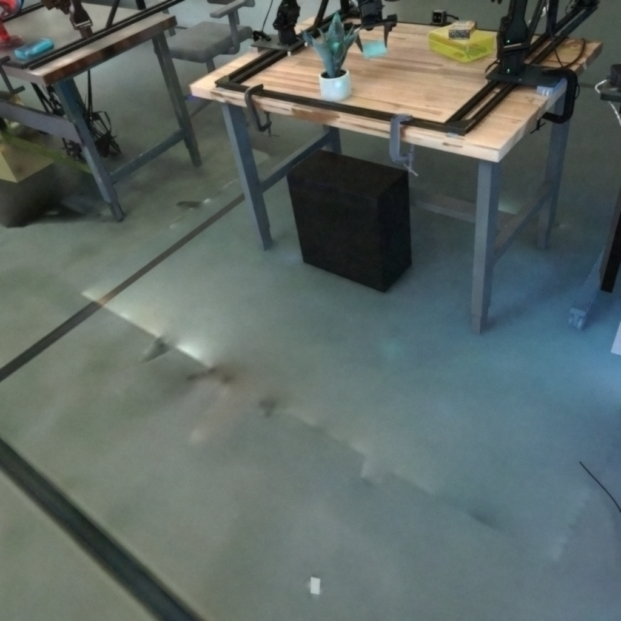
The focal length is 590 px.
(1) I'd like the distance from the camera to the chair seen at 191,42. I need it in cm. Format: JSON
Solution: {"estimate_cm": 358}
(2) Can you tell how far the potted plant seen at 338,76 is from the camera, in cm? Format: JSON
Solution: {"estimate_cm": 192}
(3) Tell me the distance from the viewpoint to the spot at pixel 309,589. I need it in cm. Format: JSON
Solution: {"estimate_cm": 161}
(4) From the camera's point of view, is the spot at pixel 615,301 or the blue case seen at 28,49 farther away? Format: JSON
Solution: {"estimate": "blue case seen at 28,49"}
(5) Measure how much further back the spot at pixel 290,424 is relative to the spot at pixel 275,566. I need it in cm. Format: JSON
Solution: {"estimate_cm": 35}
